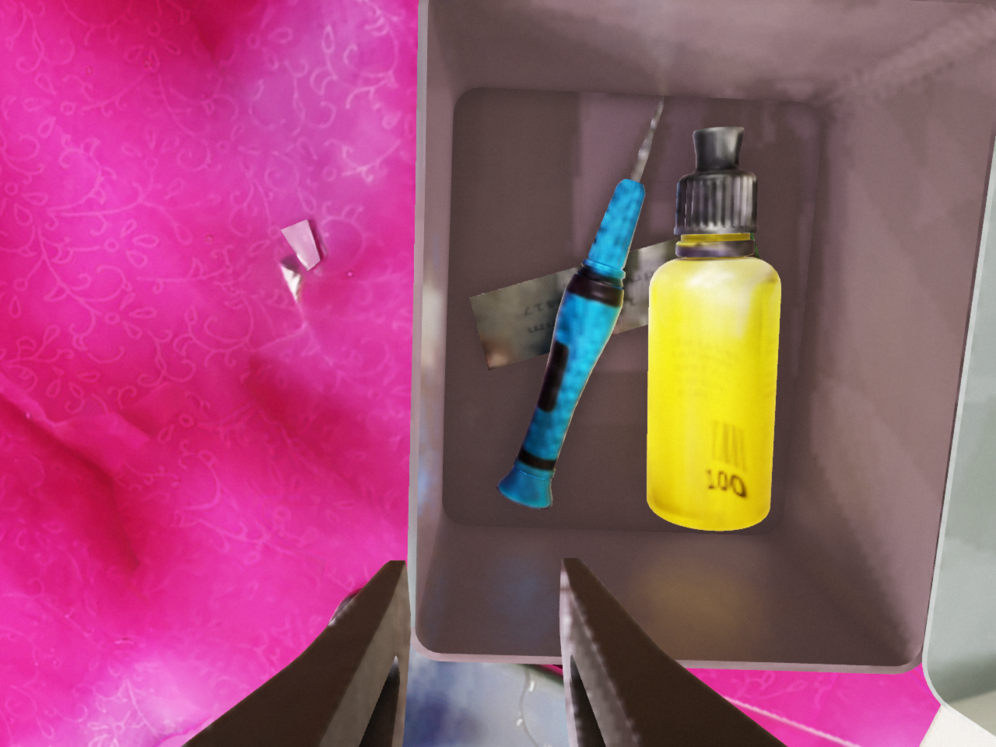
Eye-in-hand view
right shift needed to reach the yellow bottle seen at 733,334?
yes

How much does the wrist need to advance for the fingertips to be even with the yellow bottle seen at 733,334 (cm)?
about 7.5 centimeters

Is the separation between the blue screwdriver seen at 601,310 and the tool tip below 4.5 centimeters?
no

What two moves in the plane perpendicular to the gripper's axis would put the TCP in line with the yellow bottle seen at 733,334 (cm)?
right by 6.3 centimeters and up by 1.4 centimeters

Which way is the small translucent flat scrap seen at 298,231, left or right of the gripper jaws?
left

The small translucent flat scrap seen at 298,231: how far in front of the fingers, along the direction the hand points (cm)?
about 12.3 centimeters

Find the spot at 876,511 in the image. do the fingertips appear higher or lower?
lower

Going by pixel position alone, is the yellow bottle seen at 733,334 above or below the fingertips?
above

